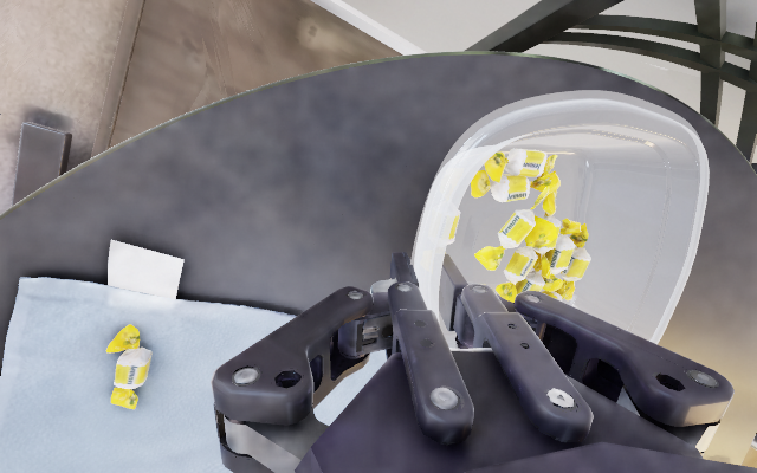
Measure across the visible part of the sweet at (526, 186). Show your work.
Physical span ≈ 5.3 cm
Edge pixels: (470, 186), (559, 186)
Span in pixels = 559 - 470 = 89 px
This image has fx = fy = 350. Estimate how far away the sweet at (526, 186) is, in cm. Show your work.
Depth = focal length * physical span / span in pixels = 350 * 5.3 / 89 = 20.8 cm
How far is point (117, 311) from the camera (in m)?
0.20
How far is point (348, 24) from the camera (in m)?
0.86
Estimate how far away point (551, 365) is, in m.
0.08
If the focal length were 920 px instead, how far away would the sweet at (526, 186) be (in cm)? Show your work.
Depth = focal length * physical span / span in pixels = 920 * 5.3 / 89 = 54.8 cm
